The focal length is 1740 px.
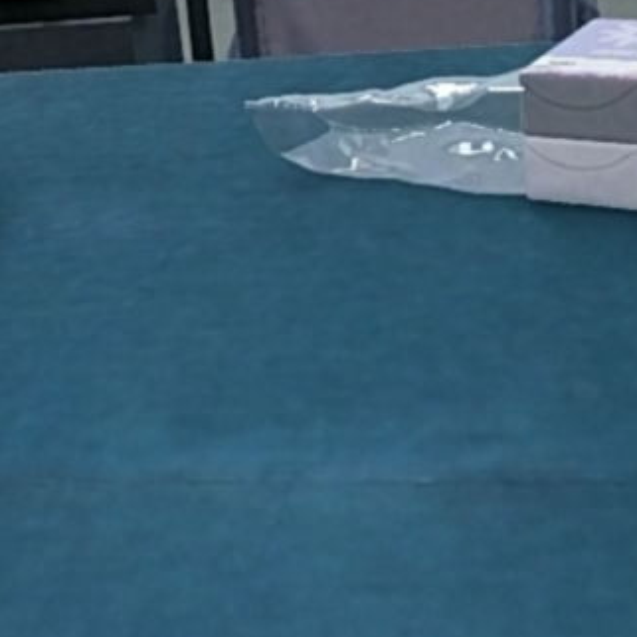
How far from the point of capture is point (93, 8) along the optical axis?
1028 mm

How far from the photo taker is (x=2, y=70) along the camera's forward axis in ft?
3.414

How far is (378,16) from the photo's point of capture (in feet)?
3.451

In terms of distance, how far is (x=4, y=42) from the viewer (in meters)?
1.033

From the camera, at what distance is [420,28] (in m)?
1.053

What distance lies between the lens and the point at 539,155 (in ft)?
2.248

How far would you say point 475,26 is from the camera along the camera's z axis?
3.443 feet
